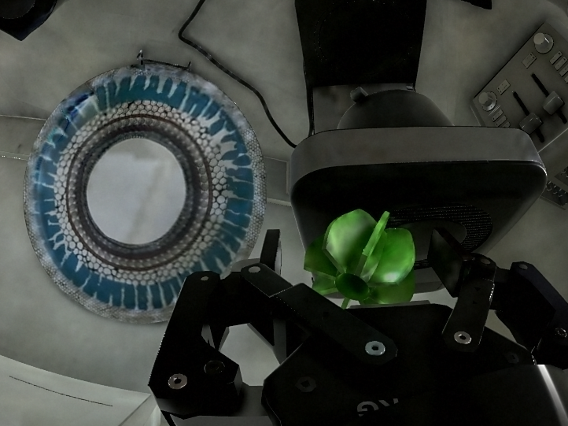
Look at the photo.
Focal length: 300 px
How far to the side of the end effector does the black power cord at (278, 129) lie?
Answer: 6.4 cm left
find the forward offset of the black power cord at (278, 129) from the fingertips along the gripper's pointing direction
Answer: 36.6 cm
Say whether the arm needs to shift left or right to align with the spot at (174, 79).
Answer: Left
How far is it, along the gripper's heading, from the fingertips to the spot at (174, 79)?
Answer: 34.2 cm
